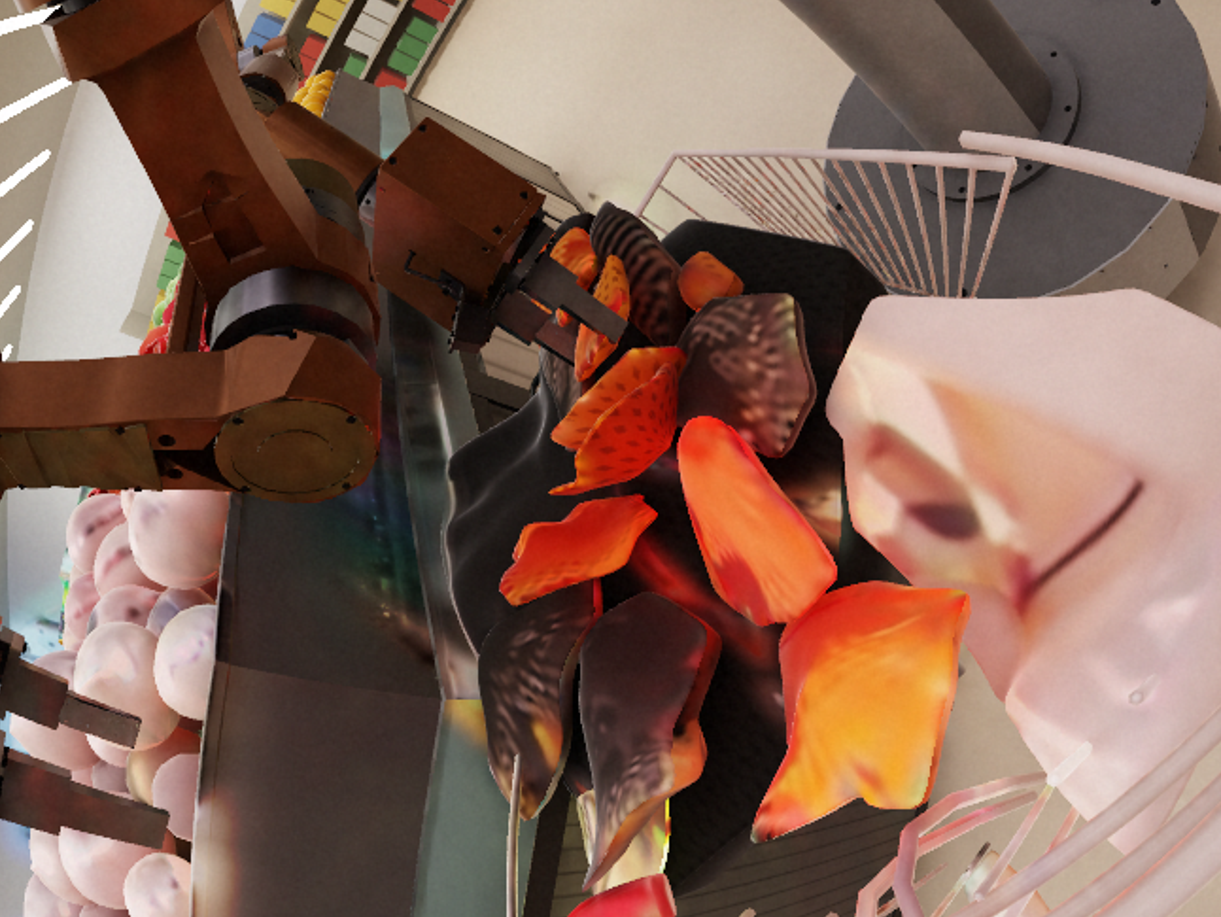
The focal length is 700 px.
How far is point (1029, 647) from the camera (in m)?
0.265
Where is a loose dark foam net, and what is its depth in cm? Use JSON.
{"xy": [738, 388], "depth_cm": 38.2}
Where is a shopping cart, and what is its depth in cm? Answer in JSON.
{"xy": [1019, 454], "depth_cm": 29.9}
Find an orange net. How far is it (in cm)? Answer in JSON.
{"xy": [872, 677], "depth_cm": 24.6}
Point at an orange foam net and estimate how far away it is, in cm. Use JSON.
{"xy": [609, 454], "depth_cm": 37.9}
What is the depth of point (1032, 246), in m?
0.632
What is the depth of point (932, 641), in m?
0.238
